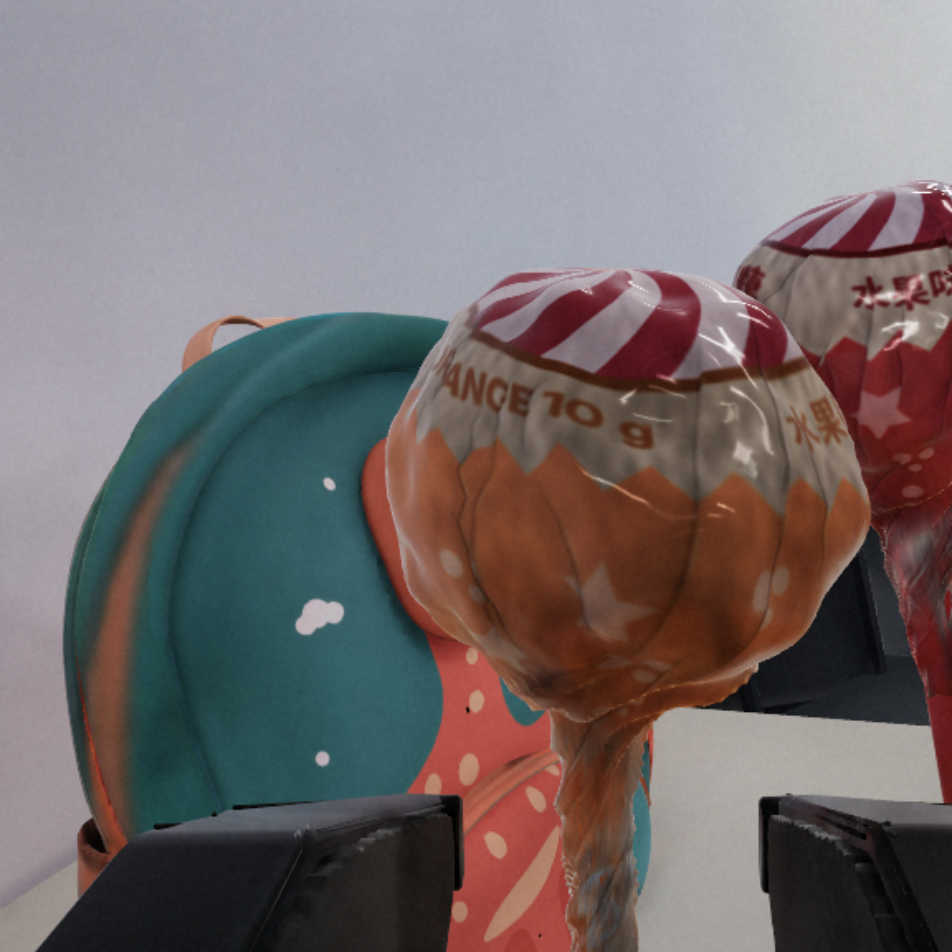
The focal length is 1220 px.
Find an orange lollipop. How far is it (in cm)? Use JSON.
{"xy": [618, 430], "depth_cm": 6.2}
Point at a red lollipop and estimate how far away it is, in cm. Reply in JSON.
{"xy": [942, 407], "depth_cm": 9.8}
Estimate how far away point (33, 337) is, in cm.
63.5
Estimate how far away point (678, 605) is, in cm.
6.1
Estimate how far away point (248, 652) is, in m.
0.37
